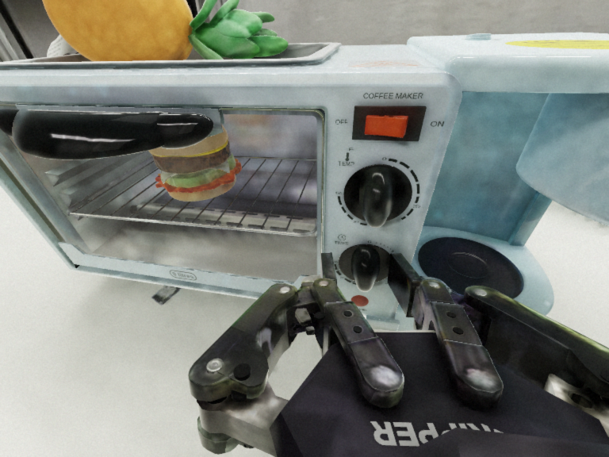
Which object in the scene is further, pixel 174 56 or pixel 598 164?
pixel 174 56

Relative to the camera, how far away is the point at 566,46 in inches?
4.72

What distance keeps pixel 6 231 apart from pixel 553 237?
2.442ft

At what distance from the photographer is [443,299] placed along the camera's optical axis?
11.2 centimetres

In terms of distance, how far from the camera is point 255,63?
138 millimetres

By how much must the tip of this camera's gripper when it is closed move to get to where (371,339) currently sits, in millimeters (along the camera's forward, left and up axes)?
(-90, 15, -10)

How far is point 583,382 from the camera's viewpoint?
8.2 cm

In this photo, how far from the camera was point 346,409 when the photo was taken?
6.8 cm

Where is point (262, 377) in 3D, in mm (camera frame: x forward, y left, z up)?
(76, 12, -43)

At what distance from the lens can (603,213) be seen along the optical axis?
124 mm

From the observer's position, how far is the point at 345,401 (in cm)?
7.0

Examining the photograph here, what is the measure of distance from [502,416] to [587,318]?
0.896 ft

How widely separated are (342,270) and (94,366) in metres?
0.22

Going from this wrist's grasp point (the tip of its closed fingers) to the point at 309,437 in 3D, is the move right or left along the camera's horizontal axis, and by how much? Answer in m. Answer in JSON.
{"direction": "left", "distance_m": 0.035}

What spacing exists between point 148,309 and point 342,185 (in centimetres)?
23.6

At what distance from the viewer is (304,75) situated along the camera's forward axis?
4.66 inches

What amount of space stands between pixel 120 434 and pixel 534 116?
0.39 meters

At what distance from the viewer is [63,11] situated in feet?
0.58

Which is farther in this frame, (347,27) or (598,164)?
(347,27)

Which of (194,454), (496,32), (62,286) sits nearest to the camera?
(194,454)

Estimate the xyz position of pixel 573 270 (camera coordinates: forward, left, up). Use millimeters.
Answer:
(285, -293, -45)

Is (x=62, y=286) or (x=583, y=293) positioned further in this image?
(x=62, y=286)

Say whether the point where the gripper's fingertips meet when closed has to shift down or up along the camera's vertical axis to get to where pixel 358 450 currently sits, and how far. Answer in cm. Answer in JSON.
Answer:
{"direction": "down", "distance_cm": 2.5}

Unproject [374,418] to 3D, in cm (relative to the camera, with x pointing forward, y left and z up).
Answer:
(6.6, -1.8, -4.8)

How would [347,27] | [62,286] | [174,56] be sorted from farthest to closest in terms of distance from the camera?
[347,27], [62,286], [174,56]

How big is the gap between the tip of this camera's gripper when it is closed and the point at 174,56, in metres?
0.23

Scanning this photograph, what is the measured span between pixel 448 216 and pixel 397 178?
0.18 meters
